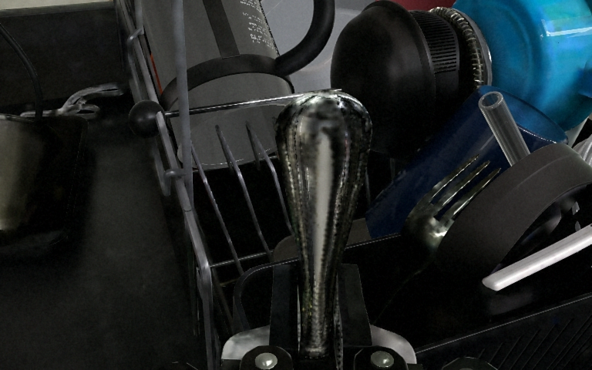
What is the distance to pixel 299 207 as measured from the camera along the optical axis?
0.440 feet

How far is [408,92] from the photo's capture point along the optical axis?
0.993 feet

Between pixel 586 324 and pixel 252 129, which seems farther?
pixel 252 129

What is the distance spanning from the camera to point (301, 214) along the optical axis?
5.36 inches

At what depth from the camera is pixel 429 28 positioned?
0.316 meters

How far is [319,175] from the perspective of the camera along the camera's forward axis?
124 mm

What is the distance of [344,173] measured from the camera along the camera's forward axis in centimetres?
12.4

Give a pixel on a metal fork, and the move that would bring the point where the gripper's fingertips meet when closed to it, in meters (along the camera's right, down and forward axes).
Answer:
(431, 233), offset (0.056, -0.011, 0.077)

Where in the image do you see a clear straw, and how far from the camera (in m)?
(512, 142), 0.236 m

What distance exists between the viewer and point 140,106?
0.980 ft

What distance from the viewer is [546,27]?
0.973 feet

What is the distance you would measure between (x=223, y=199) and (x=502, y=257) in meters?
0.310

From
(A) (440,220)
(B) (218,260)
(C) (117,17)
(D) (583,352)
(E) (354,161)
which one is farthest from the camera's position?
(C) (117,17)

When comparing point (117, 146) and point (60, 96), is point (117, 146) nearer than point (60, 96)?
Yes

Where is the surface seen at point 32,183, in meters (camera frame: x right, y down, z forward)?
(-0.221, -0.001, 0.433)

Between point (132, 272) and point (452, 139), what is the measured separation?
0.274 meters

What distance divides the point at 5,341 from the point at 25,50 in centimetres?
32.9

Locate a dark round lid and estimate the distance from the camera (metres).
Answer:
[529,210], 0.201 metres

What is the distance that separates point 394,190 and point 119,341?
0.225 meters

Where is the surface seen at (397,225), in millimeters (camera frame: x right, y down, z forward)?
(62, 25, 314)
